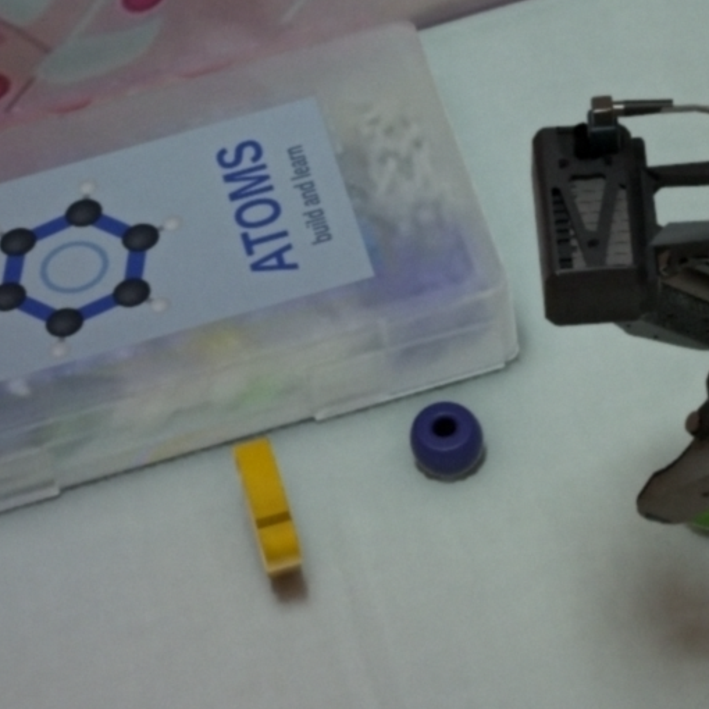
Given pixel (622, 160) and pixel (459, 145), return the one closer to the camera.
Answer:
Pixel (622, 160).
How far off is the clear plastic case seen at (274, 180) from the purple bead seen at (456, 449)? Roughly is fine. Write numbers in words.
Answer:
Fourteen centimetres.
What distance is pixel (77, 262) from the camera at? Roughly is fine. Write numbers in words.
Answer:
One hundred thirty-seven centimetres.
